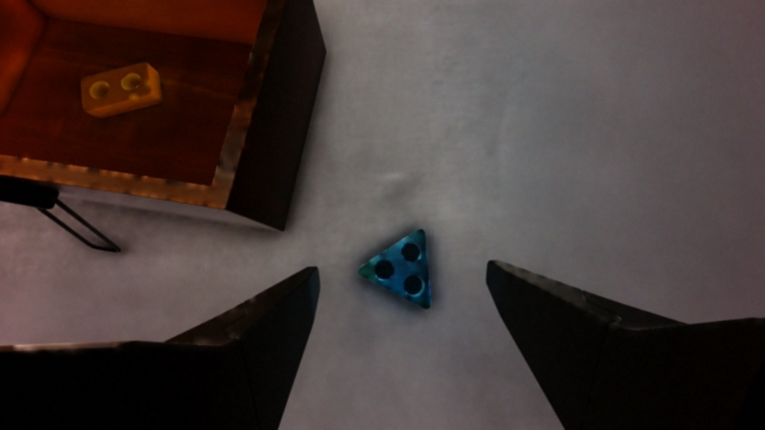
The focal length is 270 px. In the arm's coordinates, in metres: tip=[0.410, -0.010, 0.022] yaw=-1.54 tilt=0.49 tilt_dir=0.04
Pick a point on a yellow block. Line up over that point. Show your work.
Yellow block: pixel (127, 95)
Spot straight below the gripper: (396, 273)
Offset right in the picture ≈ -0.170 m
Offset up in the picture ≈ 0.120 m
Picture right, in the arm's axes = (cos(yaw), sin(yaw)) = (cos(-1.54), sin(-1.54)) = (0.031, -1.000)
Picture up, in the arm's axes = (-sin(yaw), cos(yaw)) = (1.000, 0.031)
Move = offset right × picture right + offset up × picture up = -0.170 × (0.031, -1.000) + 0.120 × (1.000, 0.031) = (0.115, 0.174) m
Target = tip + move = (0.410, -0.010) + (0.115, 0.174) = (0.525, 0.164) m
Distance to move = √(0.115² + 0.174²) = 0.209 m
Lined up already (within 0.02 m)? 0.209 ≥ 0.02, so no
